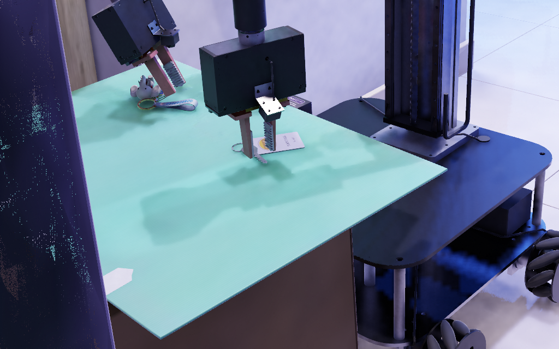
Need the farther of the elephant keychain seen at [144, 95] and the spot at [242, 127] from the camera. Tell me briefly. The elephant keychain seen at [144, 95], by depth.
distance the spot at [106, 43] and the elephant keychain seen at [144, 95]
Tell me briefly. roughly 0.66 m
what is distance between the spot at [344, 55] and the spot at [407, 336]
Tell me briefly. Roughly 1.15 m.
how far apart the spot at [244, 300] and the spot at [400, 106]
Tell me briefly. Just about 0.89 m.
How far does the spot at [407, 336] lie from the point of view of this shot? Tell me briefly. Depth: 1.75 m.
whats closer to the camera the spot at [84, 140] or the spot at [106, 43]
Tell me briefly. I'd say the spot at [84, 140].
From where this photo was taken, how far away is the spot at [344, 55]? Tell me briefly. Around 2.70 m.
Am I right that the spot at [244, 300] is closer to the camera than the spot at [400, 106], or not? Yes or no? yes
